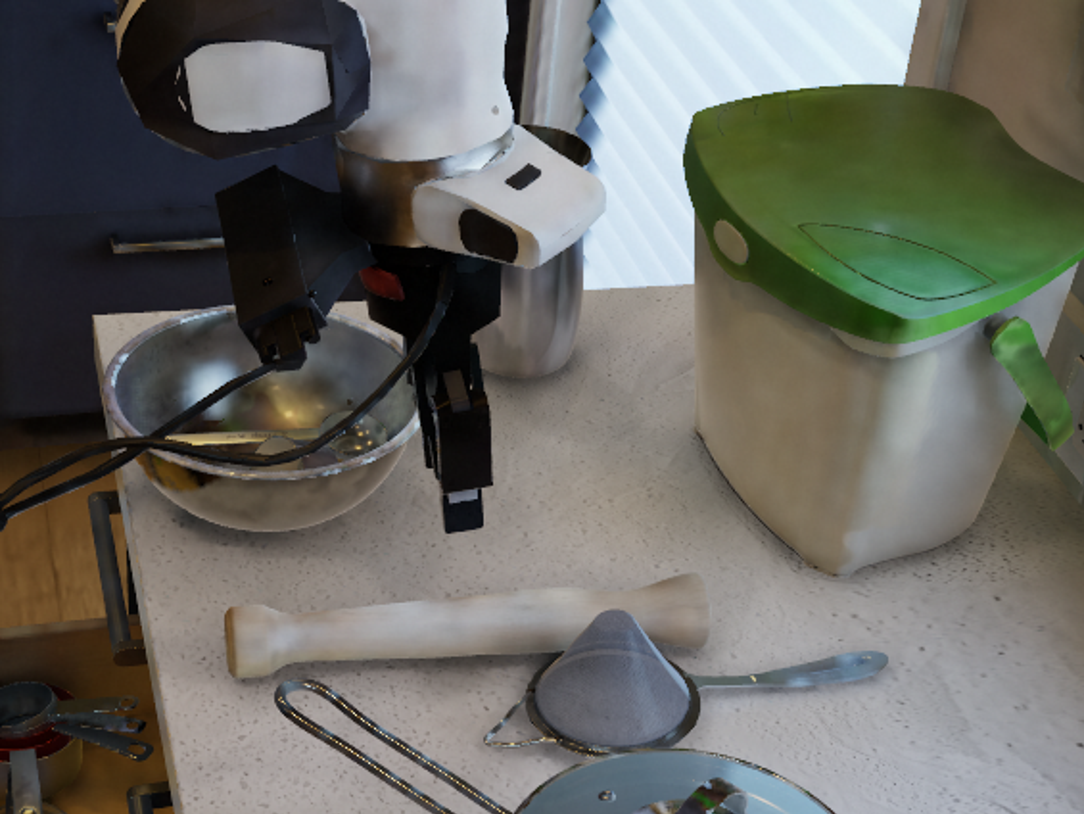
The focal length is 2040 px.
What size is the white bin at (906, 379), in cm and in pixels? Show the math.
Real size ≈ 30.7 cm
Edges: (892, 84), (909, 556)
Size in the image = √((909 − 892)² + (556 − 84)²) = 472 px
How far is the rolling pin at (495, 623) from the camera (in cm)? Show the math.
Real size ≈ 27.7 cm
Edges: (224, 641), (711, 609)
Size in the image = √((711 − 224)² + (641 − 609)²) = 488 px
Distance from the camera = focal length × real size ÷ size in the image = 2040 × 27.7 ÷ 488 = 115.8 cm
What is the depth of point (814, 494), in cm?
125.2
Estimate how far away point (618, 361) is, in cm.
147.1
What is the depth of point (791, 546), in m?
1.298
